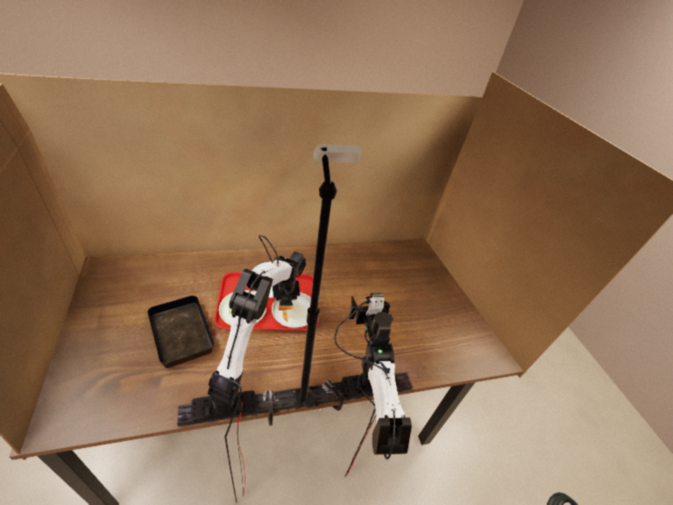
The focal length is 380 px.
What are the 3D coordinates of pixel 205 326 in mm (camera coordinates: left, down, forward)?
(498, 282, 1460)

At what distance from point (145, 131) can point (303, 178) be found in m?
0.612

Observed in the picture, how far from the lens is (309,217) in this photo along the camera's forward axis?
1781 mm

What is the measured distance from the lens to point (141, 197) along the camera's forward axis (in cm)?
151.9

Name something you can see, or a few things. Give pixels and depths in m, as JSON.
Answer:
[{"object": "black tray", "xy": [184, 339], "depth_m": 1.417}, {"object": "red tray", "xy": [226, 282], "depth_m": 1.649}]

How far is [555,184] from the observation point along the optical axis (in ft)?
4.262

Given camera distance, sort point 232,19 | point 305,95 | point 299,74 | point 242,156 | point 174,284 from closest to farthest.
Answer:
point 305,95
point 242,156
point 174,284
point 232,19
point 299,74

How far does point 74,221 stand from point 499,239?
5.607ft

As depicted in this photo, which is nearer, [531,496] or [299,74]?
[531,496]

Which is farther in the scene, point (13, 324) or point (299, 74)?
point (299, 74)

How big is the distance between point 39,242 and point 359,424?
1.636 metres

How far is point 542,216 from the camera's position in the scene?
135.7 cm

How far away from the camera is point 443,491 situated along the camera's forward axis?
1844 mm

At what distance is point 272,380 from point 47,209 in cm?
99.6

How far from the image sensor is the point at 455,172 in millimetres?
1766

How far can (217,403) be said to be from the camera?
3.847 feet

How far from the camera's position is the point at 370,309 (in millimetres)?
1311

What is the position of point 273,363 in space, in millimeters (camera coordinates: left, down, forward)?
(229, 405, 1403)
